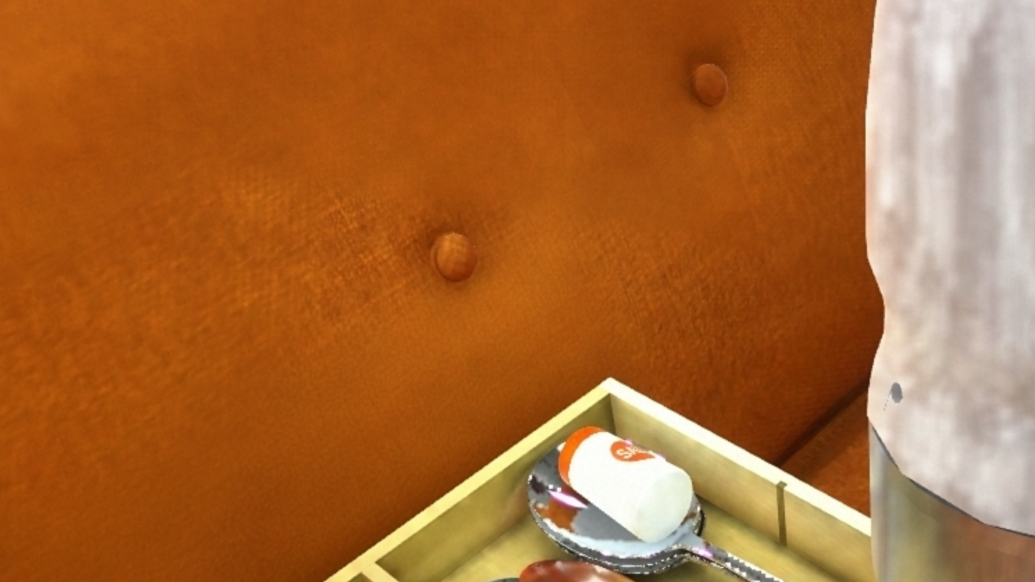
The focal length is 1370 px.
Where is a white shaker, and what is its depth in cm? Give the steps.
Pixel: (616, 468)
Opposite edges: (559, 453), (685, 516)
Size in the image = √((685 - 559)² + (516 - 453)²) = 141 px
Real size ≈ 6.1 cm
Depth = focal length · real size / size in the image = 1370 · 6.1 / 141 = 59.3 cm
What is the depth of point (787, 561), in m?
0.581
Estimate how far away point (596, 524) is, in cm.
59.8
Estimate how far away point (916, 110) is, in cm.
24.0
